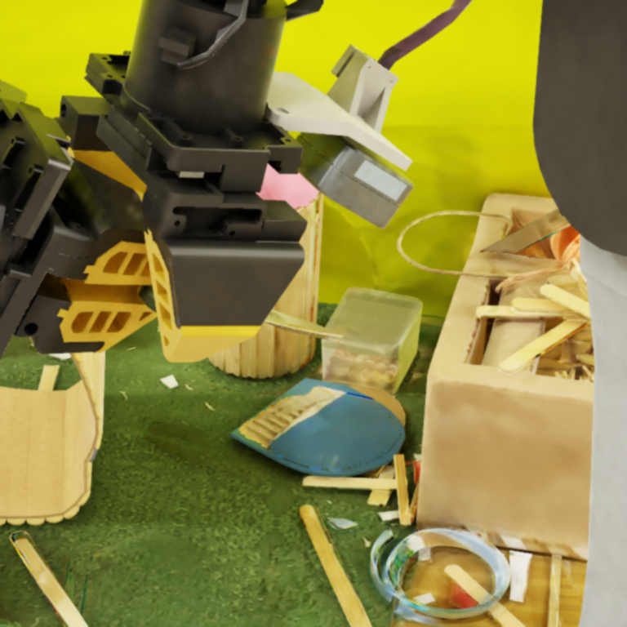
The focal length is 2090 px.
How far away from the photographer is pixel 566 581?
104.4 cm

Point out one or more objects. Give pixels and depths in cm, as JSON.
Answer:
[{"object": "craft stick", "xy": [539, 348], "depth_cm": 103.9}, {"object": "light blue ribbon coil", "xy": [409, 547], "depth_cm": 104.6}, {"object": "short stick", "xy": [313, 479], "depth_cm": 109.4}]

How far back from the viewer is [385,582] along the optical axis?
103.0 centimetres

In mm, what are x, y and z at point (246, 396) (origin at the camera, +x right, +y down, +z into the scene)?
(-37, 46, 1161)

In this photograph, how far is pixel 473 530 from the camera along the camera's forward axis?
105.9 cm

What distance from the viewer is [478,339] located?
3.511 feet

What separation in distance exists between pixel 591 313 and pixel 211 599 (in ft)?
1.32

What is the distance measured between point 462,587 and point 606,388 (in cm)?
37.6

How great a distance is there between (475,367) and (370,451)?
0.11 metres

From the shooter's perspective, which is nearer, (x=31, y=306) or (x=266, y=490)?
(x=31, y=306)

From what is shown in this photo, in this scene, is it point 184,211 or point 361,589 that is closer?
point 184,211

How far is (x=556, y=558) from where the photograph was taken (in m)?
1.06

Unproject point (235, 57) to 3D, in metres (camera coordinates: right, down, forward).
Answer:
(-0.030, -0.098, 0.803)

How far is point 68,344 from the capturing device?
84.1 cm

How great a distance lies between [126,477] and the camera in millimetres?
1097

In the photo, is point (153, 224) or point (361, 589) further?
point (361, 589)

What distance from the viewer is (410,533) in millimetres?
1063

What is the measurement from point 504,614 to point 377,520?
0.294ft
